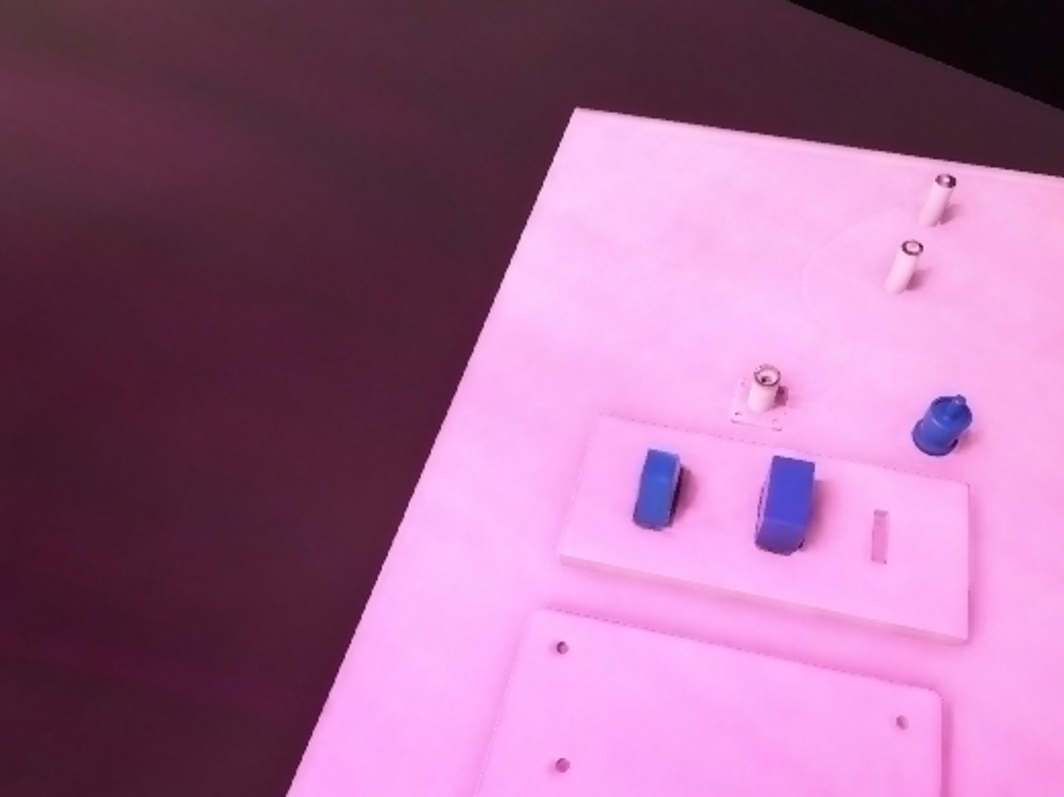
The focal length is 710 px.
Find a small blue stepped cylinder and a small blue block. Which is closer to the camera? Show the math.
Small blue stepped cylinder: at (932, 440), depth: about 22.4 cm
Small blue block: at (648, 507), depth: about 20.1 cm
Depths: 20.1 < 22.4
Closer: small blue block
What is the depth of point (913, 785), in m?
0.174
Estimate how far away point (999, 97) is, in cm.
32.7
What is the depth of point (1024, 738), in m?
0.187
